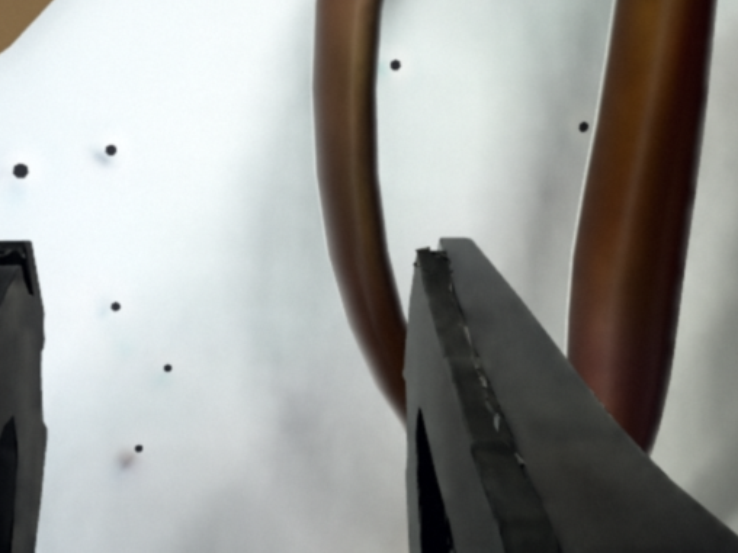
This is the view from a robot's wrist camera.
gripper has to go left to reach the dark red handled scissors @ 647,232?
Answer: no
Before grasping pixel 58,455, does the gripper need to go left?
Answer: yes
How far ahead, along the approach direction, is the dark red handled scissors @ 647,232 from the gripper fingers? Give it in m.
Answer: 0.04 meters
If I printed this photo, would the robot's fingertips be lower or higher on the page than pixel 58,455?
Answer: higher
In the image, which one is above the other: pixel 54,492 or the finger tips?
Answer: the finger tips
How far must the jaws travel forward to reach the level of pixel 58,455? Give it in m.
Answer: 0.04 meters
